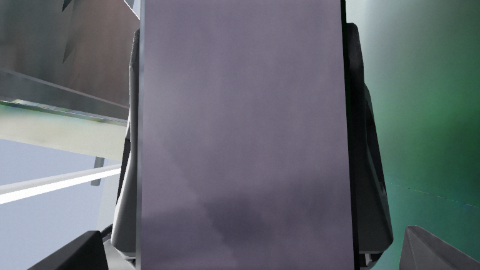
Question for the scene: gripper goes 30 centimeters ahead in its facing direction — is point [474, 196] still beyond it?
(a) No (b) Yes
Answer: (a) No
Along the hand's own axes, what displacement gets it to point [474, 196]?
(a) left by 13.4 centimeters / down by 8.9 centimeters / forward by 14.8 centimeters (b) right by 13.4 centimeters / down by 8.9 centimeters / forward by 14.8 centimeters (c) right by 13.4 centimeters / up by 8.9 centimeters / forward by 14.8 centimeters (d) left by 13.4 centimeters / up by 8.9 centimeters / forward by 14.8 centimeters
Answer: (b) right by 13.4 centimeters / down by 8.9 centimeters / forward by 14.8 centimeters
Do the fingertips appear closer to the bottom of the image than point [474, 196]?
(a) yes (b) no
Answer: (a) yes
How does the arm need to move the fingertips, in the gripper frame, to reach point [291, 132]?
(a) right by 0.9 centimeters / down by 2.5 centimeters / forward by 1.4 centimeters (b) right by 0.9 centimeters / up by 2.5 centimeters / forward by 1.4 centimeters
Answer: (b) right by 0.9 centimeters / up by 2.5 centimeters / forward by 1.4 centimeters
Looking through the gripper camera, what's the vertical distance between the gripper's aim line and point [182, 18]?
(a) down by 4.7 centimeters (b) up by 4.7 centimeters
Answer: (b) up by 4.7 centimeters
